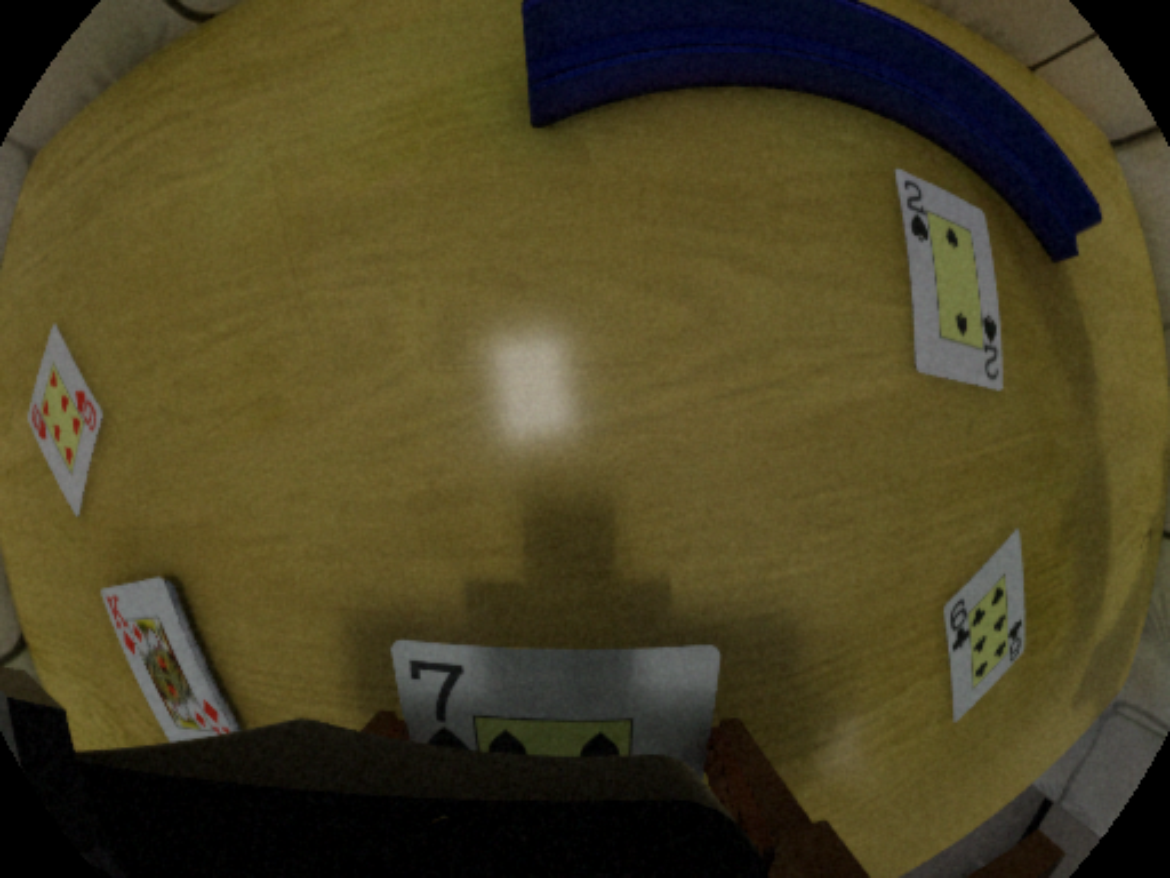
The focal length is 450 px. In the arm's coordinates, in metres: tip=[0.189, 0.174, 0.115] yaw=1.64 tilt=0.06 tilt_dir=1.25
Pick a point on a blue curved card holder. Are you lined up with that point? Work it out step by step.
Blue curved card holder: at (558, 42)
Where the gripper would land: (556, 639)
Error right in the image ≈ -0.001 m
Error up in the image ≈ 0.182 m
Image right, in the arm's axes = (cos(yaw), sin(yaw)) = (cos(1.64), sin(1.64)) = (-0.069, 0.998)
Image up, in the arm's axes = (-sin(yaw), cos(yaw)) = (-0.998, -0.069)
Move = error right × image right + error up × image up = -0.001 × (-0.069, 0.998) + 0.182 × (-0.998, -0.069) = (-0.182, -0.014) m
Goal = tip + move = (0.189, 0.174) + (-0.182, -0.014) = (0.007, 0.160) m
Length of the move = √((-0.182)² + (-0.014)²) = 0.183 m
Lined up (within 0.02 m)? 0.183 ≥ 0.02, so no
